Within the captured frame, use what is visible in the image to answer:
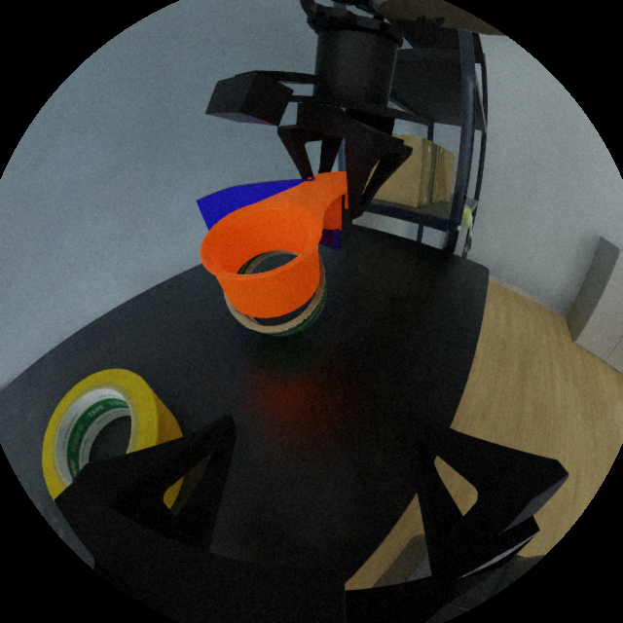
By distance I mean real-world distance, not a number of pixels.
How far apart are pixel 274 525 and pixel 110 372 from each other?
0.508 ft

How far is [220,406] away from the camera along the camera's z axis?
0.506ft

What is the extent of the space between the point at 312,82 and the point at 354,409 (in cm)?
21.3

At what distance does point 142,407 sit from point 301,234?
0.536ft

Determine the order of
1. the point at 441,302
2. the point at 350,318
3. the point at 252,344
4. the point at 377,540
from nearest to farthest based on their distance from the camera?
the point at 377,540 < the point at 252,344 < the point at 350,318 < the point at 441,302

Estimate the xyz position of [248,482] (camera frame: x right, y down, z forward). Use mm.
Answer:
(-38, 103, 111)

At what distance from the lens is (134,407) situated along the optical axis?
10.7 cm

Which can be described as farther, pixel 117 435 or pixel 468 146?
pixel 468 146

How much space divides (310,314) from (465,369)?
0.148 m

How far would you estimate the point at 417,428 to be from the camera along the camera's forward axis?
8.7 centimetres

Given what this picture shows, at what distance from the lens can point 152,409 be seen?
10.8 centimetres

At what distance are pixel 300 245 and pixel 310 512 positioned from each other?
0.611 feet

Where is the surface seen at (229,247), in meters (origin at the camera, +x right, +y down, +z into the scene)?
(-0.063, -0.049, 0.167)

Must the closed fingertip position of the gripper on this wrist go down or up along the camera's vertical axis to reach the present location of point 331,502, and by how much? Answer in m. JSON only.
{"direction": "down", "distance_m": 0.053}

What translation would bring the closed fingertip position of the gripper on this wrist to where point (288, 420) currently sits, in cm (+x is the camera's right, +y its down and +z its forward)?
(-2.0, 1.9, 4.5)

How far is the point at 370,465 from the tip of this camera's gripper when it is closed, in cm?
5.3

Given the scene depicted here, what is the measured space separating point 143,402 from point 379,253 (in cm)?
37.1

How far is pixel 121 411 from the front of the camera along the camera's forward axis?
13.1 centimetres

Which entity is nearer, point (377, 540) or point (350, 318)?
point (377, 540)

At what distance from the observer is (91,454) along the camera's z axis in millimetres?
100

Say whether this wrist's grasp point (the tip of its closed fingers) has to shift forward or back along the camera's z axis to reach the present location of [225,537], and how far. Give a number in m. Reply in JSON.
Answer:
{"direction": "back", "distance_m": 0.023}

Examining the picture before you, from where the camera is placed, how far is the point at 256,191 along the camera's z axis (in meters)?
0.193

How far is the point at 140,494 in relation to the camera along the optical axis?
0.117ft

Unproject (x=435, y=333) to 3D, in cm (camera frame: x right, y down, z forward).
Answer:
(12.6, 2.2, 21.2)

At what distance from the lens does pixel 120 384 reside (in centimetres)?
11.9

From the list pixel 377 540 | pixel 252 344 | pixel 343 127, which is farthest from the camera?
pixel 252 344

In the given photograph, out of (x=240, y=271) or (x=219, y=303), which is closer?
(x=240, y=271)
